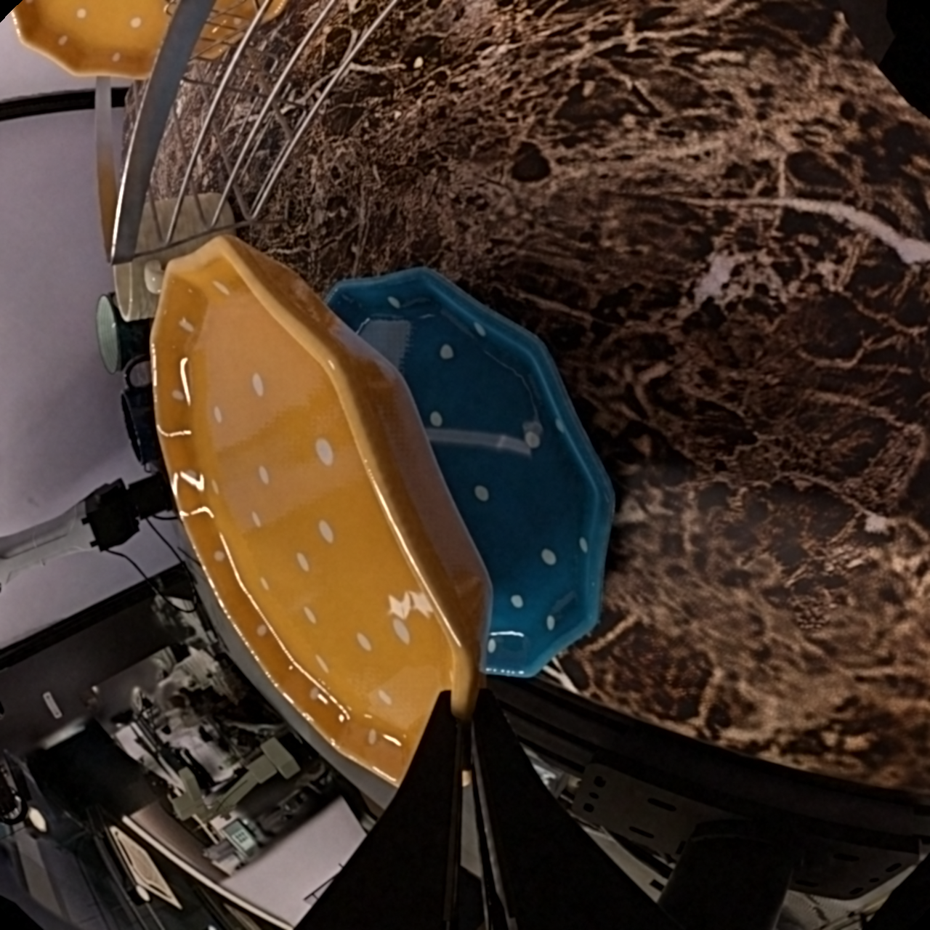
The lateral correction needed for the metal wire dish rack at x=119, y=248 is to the left.
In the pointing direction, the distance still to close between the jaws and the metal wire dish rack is 11.7cm.
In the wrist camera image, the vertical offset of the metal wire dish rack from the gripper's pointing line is 12.4cm up.
